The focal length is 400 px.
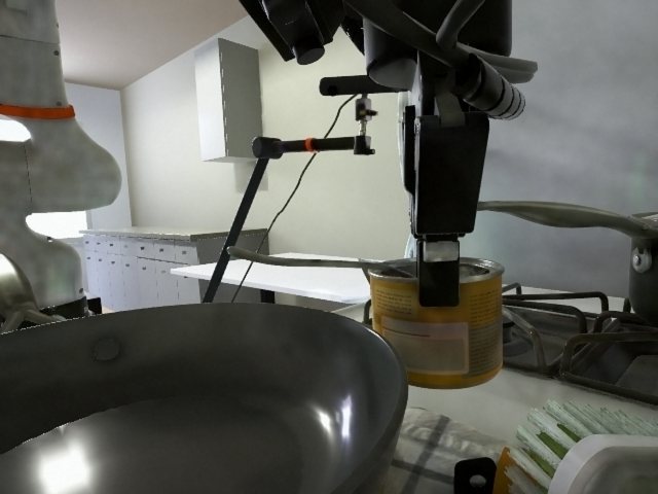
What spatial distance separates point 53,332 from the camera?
0.21m

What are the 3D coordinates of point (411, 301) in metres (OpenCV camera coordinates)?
(0.047, 0.031, 0.230)

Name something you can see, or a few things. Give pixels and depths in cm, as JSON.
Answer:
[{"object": "dark grey saucepan", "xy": [581, 217], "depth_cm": 27.8}, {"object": "steel spoon", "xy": [244, 254], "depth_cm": 22.0}, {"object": "grate", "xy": [597, 336], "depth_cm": 32.8}]

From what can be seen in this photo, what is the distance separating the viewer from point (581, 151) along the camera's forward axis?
1.905 ft

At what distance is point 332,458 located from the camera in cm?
14.8

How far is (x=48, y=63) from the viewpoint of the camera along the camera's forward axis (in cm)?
53.6

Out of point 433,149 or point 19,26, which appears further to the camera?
point 19,26

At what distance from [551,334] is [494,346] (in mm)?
329

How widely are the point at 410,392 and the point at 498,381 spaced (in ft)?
0.26

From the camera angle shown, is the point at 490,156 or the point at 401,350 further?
the point at 490,156

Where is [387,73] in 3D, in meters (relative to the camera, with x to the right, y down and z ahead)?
(0.031, -0.091, 0.211)

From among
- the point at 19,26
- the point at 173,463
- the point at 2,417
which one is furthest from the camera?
the point at 19,26

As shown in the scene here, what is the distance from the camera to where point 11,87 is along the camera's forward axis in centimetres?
51.4

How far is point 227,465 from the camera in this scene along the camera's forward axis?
153 millimetres

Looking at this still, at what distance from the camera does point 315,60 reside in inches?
10.17

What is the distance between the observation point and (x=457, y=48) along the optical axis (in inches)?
4.20

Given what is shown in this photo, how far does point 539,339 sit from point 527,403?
68 millimetres

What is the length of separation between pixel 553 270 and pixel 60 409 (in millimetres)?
644
